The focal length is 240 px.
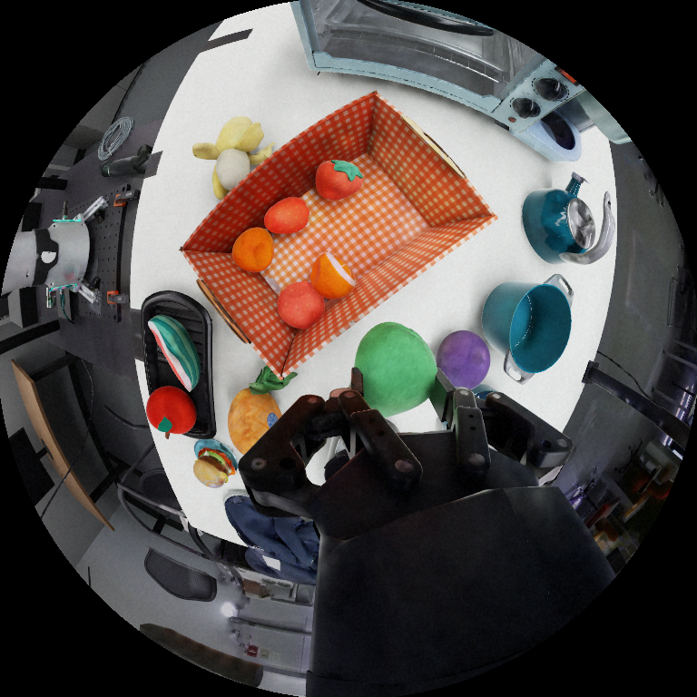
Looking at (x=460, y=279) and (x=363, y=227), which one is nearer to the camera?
(x=363, y=227)

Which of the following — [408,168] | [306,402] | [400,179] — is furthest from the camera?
[400,179]

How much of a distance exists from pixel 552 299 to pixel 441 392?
26.2 cm

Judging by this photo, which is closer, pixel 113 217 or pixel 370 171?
pixel 370 171

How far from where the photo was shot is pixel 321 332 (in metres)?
0.238

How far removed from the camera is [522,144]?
214 millimetres

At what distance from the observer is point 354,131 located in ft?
0.608

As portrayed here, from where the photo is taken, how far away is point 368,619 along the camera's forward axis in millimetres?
20

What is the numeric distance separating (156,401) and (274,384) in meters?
0.196

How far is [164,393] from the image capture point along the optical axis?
292 mm

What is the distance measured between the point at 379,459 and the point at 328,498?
2.1 centimetres

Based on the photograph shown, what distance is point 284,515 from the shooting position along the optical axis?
76 mm

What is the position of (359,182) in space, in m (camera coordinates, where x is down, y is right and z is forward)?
(-0.183, 0.013, 0.224)

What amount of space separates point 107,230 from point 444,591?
667 millimetres

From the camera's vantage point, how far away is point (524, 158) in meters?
0.223

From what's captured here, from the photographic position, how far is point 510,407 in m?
0.101

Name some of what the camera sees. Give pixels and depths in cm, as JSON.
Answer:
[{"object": "teal pot", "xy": [523, 328], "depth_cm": 30.7}, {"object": "orange plush fruit", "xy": [327, 280], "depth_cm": 24.1}, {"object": "watermelon slice plush", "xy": [171, 330], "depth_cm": 28.5}, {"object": "yellow plush toy", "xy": [237, 167], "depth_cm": 20.4}, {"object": "teal toy kettle", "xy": [551, 242], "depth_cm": 22.7}, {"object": "black chair", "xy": [161, 490], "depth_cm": 93.2}]

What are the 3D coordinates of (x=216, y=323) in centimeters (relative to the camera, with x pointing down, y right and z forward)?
(-3.7, -19.4, 31.9)
